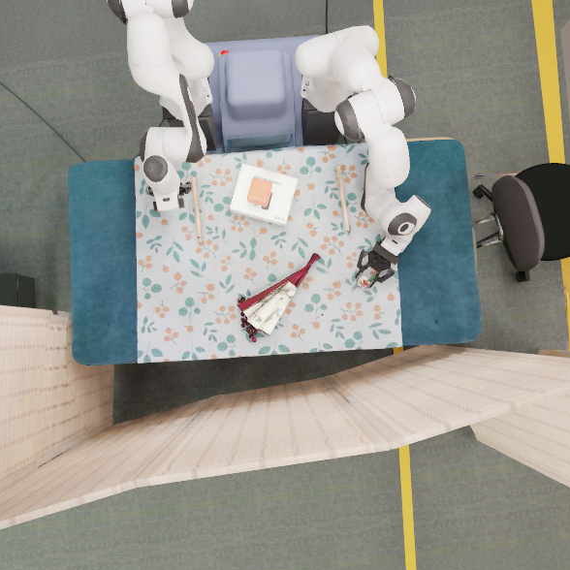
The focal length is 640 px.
Give me the range from the camera to the office chair at (538, 200).
2.59 m

Which one is more in the foreground, the white cardboard box at (281, 193) or the surface at (400, 402)?
the surface at (400, 402)

how about the surface at (475, 200), is it farther than 6 m from the camera
Return a boolean.
false

what's the real distance the surface at (189, 353) to the white cardboard box at (281, 193)
0.64 m

the surface at (189, 353) further than 4.4 m from cam
Return a boolean.
false

